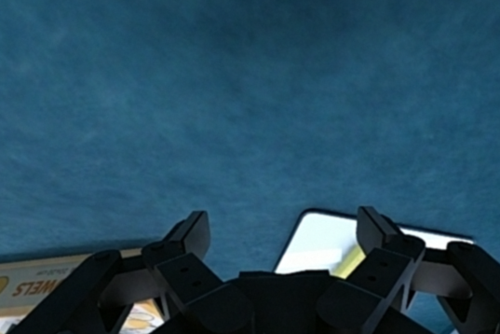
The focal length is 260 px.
(1) Find the distance between the spot at (304, 242) and the camera. Give it in meters.
Solution: roughly 0.307m
(2) What's the depth of the spot at (343, 215) in this frame (meters)?
Solution: roughly 0.276m
(3) In the wrist camera image, what side-to-side and up-down translation aligns the tool tip with the spot at (304, 242) (meters)?
Solution: right 0.026m; down 0.087m
(4) Is the spot at (343, 215) to the gripper's left or to its right?
Solution: right
